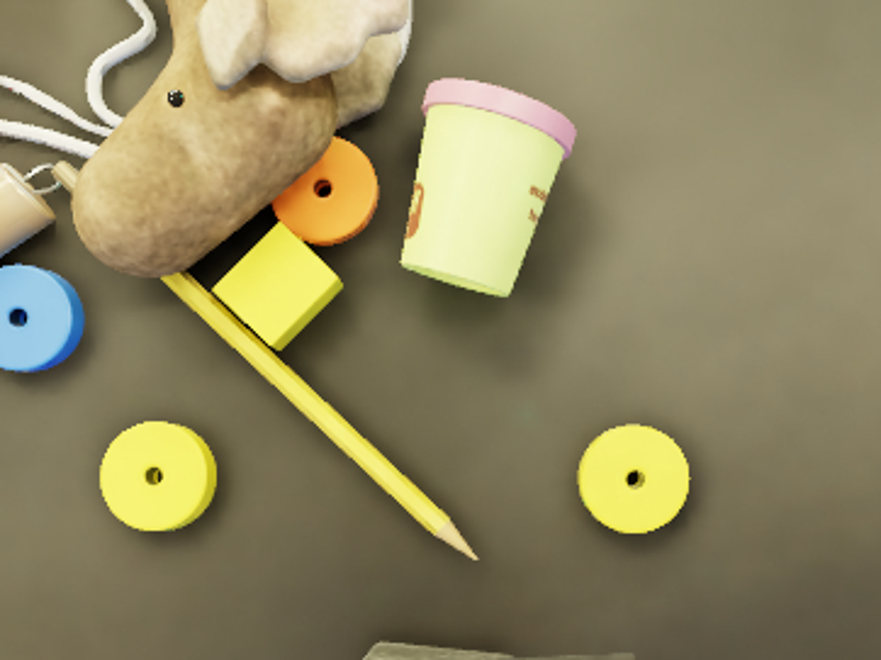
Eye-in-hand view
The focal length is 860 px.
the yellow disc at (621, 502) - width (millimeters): 37
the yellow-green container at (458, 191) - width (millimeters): 40
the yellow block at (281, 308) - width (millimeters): 31
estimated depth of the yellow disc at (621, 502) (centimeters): 28.6
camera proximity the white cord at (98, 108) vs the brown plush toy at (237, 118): brown plush toy
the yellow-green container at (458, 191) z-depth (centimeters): 25.9
